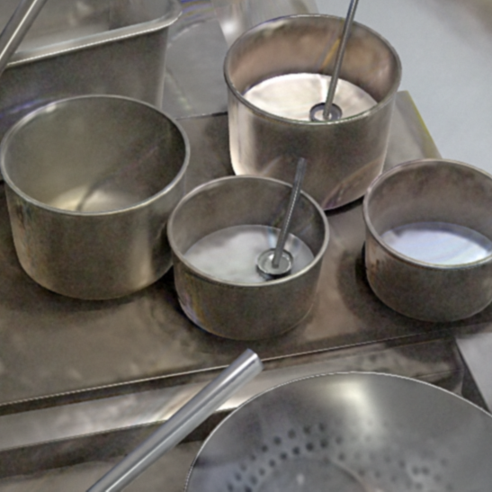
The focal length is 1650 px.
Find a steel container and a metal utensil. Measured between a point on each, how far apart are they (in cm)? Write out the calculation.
Steel container: at (76, 169), depth ~ 149.3 cm
Metal utensil: at (270, 260), depth ~ 142.0 cm
Difference across the image ~ 19.4 cm
Depth difference = 149.3 - 142.0 = 7.3 cm
Straight-line distance = sqrt(difference across the image**2 + depth difference**2) = sqrt(19.4**2 + 7.3**2) = 20.7 cm
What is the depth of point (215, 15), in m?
1.752
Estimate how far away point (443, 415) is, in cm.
130.7
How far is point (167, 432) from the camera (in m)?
1.237
